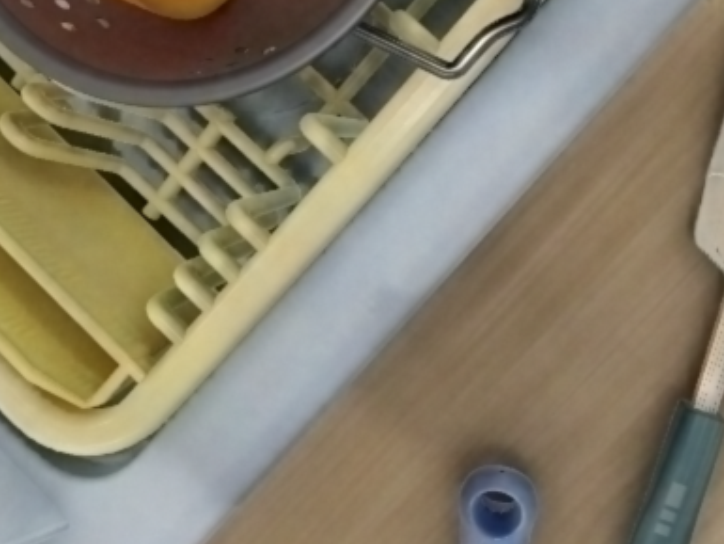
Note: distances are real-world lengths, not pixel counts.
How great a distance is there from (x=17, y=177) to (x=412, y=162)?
90mm

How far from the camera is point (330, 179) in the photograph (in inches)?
4.97

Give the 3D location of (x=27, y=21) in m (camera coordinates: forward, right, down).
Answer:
(0.133, -0.062, -0.047)

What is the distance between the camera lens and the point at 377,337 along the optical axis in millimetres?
134

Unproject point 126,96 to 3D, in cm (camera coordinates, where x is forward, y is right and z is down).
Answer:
(12.7, -4.1, -3.2)

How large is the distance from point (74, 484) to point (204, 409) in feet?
0.110

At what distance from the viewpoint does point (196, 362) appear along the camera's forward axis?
13.8 centimetres

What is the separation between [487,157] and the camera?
4.86 inches

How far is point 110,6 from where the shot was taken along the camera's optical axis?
148mm

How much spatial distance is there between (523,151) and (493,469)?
116 millimetres

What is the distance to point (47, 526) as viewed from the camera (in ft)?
0.506

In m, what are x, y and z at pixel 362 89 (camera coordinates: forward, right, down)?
(0.182, 0.001, -0.049)

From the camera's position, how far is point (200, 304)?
0.137 metres

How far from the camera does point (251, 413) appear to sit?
0.143 metres

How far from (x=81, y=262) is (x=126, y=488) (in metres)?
0.047

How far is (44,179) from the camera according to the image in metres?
0.166
